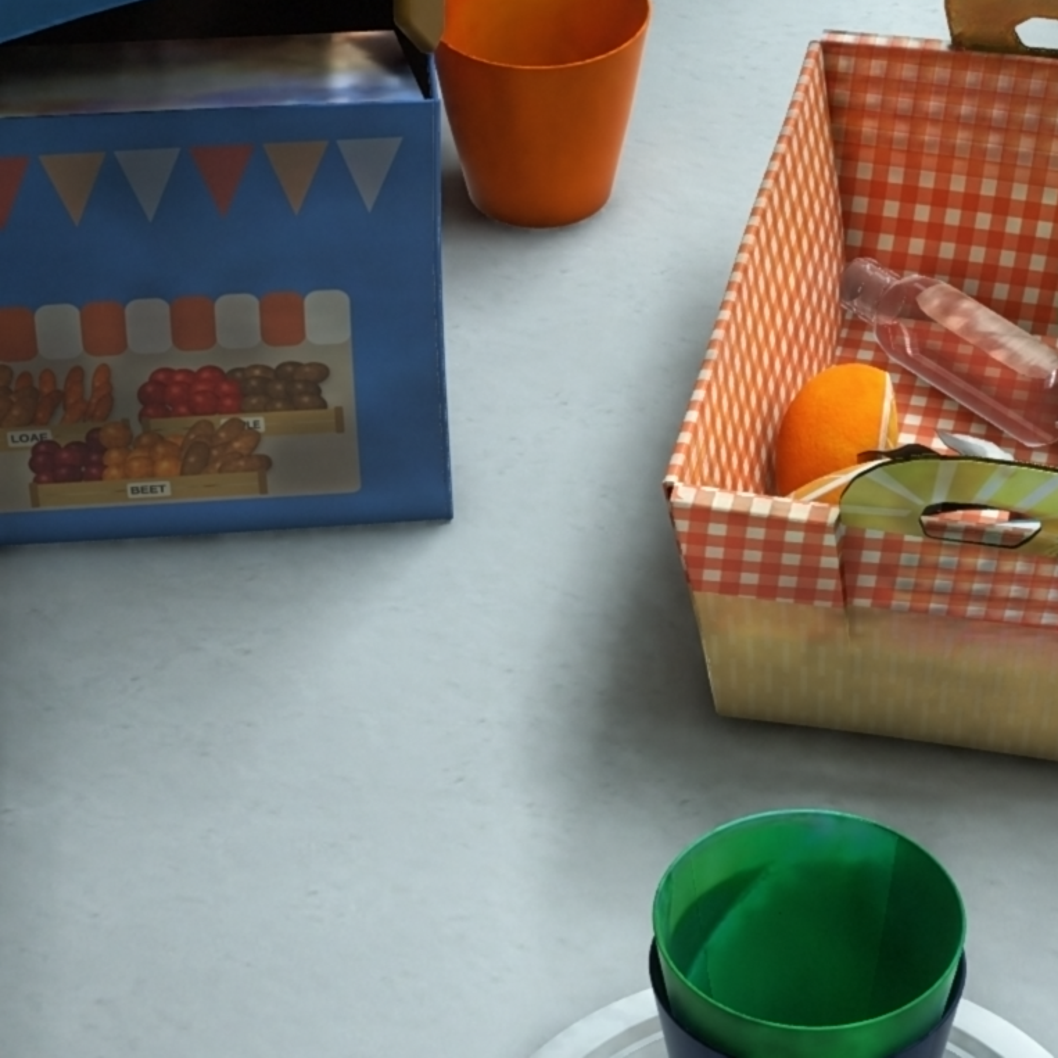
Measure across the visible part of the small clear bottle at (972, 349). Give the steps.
Actual size ≈ 3.1 cm
Opposite edges: (945, 393), (996, 313)
Size in pixels = √((996 - 945)² + (393 - 313)²) = 95 px
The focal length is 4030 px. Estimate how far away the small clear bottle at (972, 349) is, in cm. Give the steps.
Depth = focal length × actual size / size in pixels = 4030 × 3.1 / 95 = 131.5 cm
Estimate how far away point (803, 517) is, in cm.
114.5
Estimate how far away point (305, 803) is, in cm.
119.4
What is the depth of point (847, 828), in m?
1.051
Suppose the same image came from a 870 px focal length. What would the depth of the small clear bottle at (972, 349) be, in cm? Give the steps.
Depth = focal length × actual size / size in pixels = 870 × 3.1 / 95 = 28.4 cm
